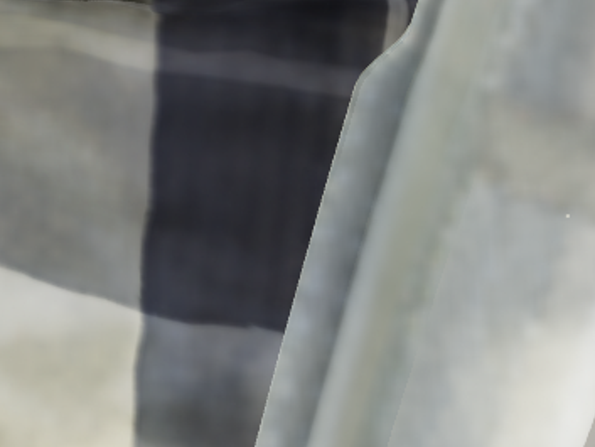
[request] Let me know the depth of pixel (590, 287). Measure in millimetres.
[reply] 114 mm.
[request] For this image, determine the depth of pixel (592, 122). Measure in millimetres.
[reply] 114 mm.
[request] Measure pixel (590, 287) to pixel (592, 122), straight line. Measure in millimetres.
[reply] 14 mm.
